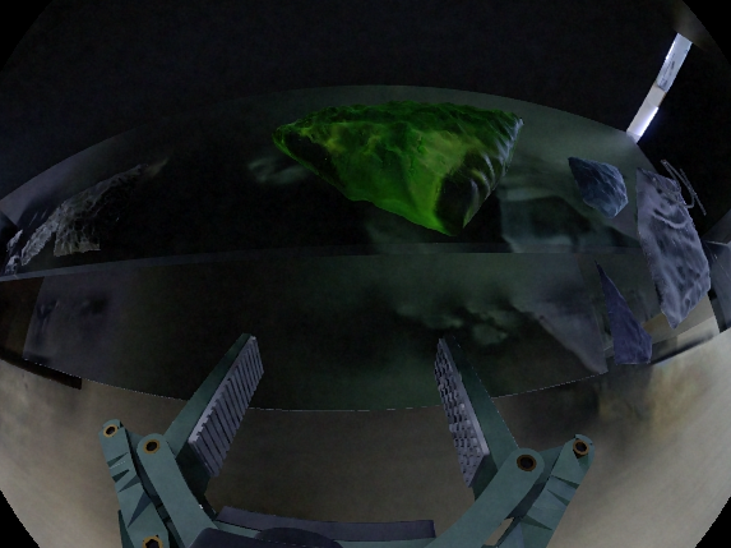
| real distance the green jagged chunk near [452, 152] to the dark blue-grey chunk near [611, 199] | 242 millimetres |
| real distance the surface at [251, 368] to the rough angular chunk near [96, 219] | 334 millimetres |
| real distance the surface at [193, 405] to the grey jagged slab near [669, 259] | 468 millimetres |
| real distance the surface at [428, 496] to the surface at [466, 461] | 931 millimetres |
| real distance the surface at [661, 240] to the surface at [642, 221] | 36 millimetres |
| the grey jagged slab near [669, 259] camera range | 222 millimetres |
